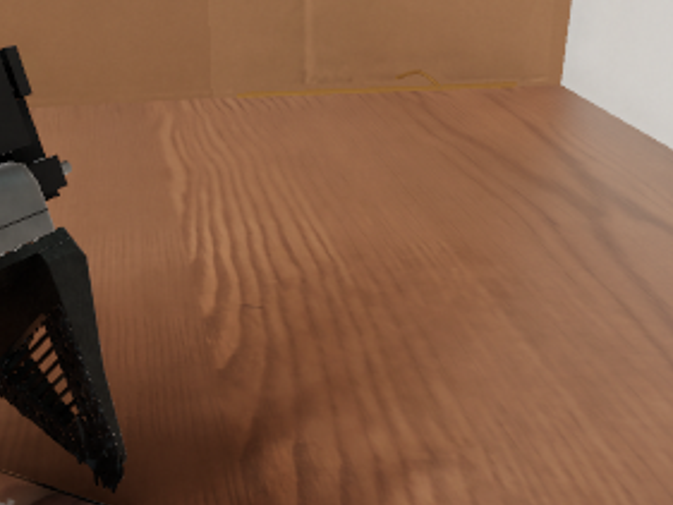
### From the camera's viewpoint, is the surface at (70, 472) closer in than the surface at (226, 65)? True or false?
True

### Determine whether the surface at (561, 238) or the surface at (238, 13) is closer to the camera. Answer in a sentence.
Of the surface at (238, 13) and the surface at (561, 238), the one nearer the lens is the surface at (561, 238).

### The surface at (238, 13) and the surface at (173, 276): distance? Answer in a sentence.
The distance separating the surface at (238, 13) and the surface at (173, 276) is roughly 427 mm.

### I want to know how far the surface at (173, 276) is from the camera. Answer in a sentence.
The picture puts the surface at (173, 276) at a depth of 640 mm.

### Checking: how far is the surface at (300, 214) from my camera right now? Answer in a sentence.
In camera coordinates, the surface at (300, 214) has a depth of 738 mm.

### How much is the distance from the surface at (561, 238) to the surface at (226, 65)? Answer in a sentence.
distance from the surface at (561, 238) to the surface at (226, 65) is roughly 420 mm

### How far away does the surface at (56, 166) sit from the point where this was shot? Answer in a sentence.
The picture puts the surface at (56, 166) at a depth of 357 mm.

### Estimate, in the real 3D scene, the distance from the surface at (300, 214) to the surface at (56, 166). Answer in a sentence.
The Euclidean distance from the surface at (300, 214) to the surface at (56, 166) measures 386 mm.

